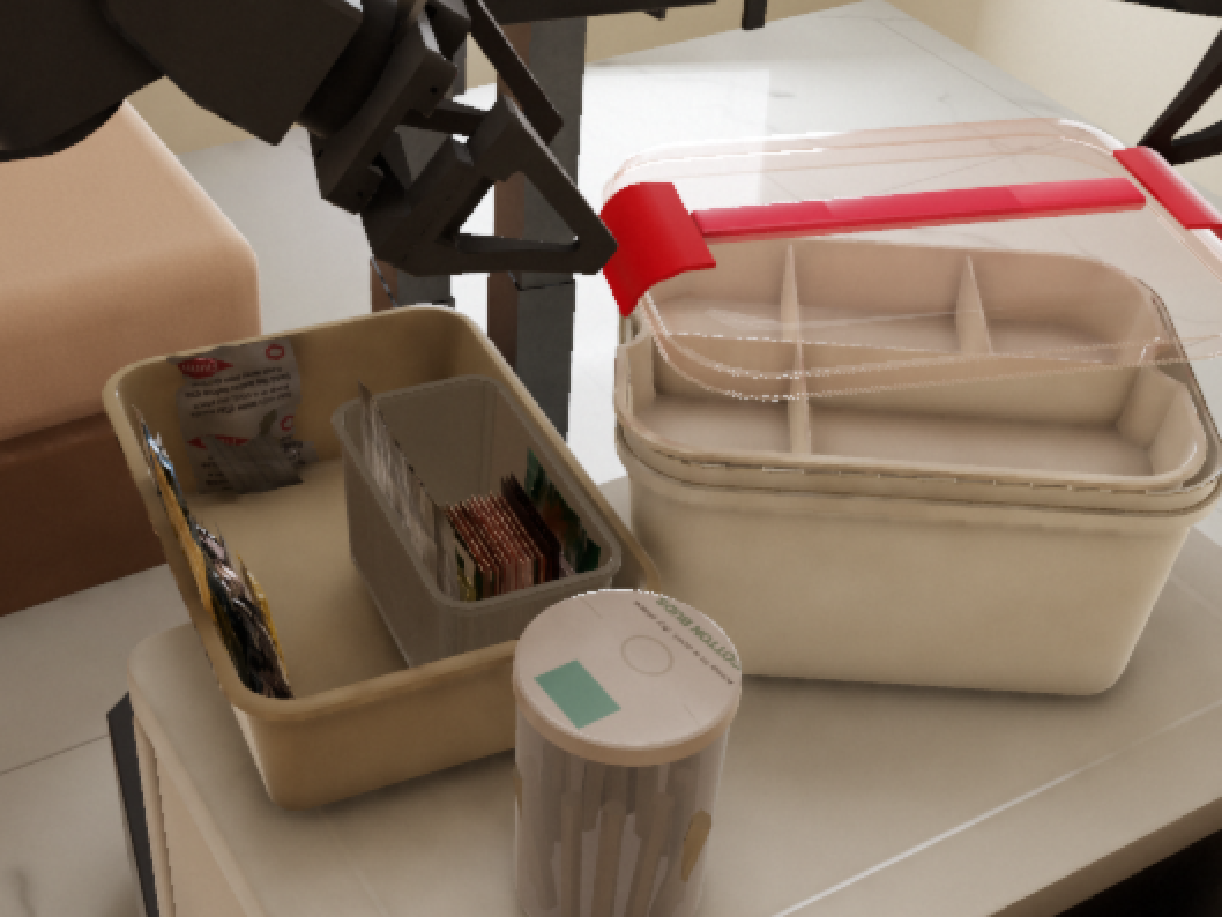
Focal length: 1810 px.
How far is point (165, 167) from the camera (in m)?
2.337
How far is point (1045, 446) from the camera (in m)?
0.784
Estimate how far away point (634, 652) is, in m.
0.640
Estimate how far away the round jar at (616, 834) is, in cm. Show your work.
Real size ≈ 7.3 cm
Edges: (515, 826), (708, 843)
Size in the image = √((708 - 515)² + (843 - 826)²) = 194 px
Depth = focal length × real size / size in the image = 1810 × 7.3 / 194 = 68.1 cm
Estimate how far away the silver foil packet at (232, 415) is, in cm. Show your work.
Real size ≈ 5.9 cm
Edges: (180, 427), (299, 400)
Size in the image = √((299 - 180)² + (427 - 400)²) = 122 px
Depth = focal length × real size / size in the image = 1810 × 5.9 / 122 = 87.5 cm
